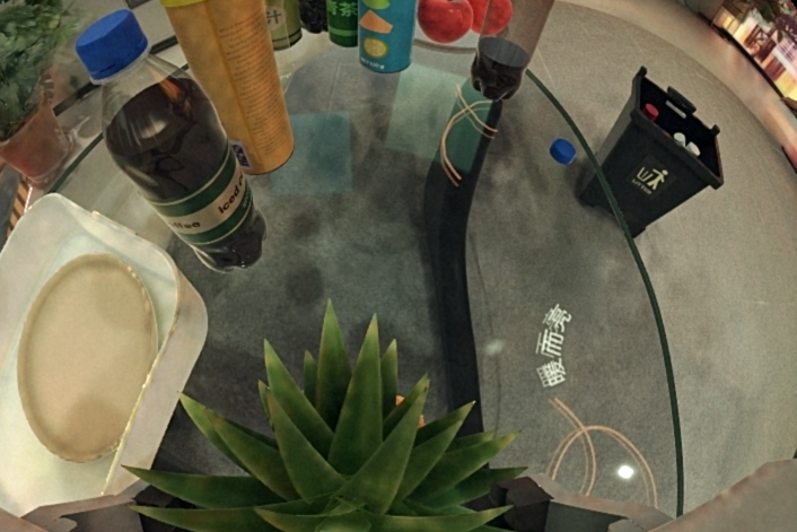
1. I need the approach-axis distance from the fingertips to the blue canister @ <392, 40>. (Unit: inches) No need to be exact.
~9 in
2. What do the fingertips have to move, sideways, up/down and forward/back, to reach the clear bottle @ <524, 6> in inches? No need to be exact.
right 6 in; up 13 in; forward 5 in
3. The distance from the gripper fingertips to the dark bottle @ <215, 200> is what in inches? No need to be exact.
~7 in
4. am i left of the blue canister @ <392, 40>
yes
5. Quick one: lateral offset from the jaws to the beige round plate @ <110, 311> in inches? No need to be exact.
left 9 in
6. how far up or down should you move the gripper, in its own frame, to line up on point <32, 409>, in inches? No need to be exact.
down 2 in
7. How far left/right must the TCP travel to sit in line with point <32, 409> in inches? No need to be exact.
left 13 in
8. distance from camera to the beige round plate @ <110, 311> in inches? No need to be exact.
~11 in
